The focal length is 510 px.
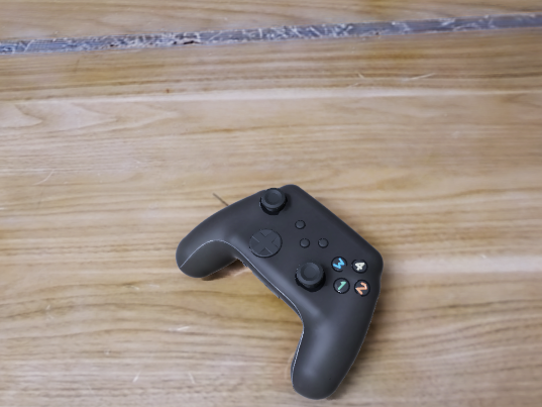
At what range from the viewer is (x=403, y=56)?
494 millimetres

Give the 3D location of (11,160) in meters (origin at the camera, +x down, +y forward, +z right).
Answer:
(-0.040, 0.476, -0.237)

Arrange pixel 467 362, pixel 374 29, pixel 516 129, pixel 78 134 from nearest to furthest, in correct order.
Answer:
pixel 467 362 < pixel 516 129 < pixel 78 134 < pixel 374 29

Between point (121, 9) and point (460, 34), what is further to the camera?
point (121, 9)

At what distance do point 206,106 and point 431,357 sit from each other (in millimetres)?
296

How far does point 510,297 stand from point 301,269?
0.537 ft

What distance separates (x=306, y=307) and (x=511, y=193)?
0.676 ft

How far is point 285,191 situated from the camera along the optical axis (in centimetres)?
38.7

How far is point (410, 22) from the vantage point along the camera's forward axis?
0.515 m

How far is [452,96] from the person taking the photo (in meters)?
0.465

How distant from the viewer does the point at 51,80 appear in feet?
1.705

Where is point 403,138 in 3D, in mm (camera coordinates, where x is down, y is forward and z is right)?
(-58, 448, 119)

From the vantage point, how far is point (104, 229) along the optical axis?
43.3 cm

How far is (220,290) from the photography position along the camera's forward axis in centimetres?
39.8

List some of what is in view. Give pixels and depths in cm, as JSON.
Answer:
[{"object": "black game controller", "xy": [326, 297], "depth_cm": 34.2}]

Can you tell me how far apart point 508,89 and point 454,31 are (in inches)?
3.41

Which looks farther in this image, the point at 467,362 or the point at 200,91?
the point at 200,91

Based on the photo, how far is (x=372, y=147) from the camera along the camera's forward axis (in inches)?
17.58
